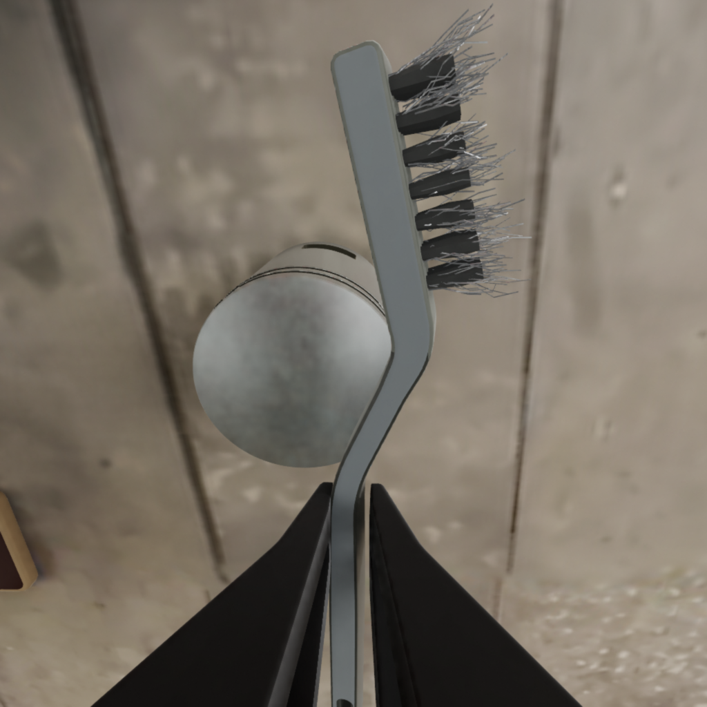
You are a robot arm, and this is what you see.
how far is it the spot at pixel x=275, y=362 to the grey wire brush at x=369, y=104 around 7.4 centimeters
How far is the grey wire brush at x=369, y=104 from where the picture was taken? around 6.5 centimeters
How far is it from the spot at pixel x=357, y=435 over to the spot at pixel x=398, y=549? around 2.4 centimeters
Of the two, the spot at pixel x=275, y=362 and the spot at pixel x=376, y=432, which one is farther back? the spot at pixel x=275, y=362
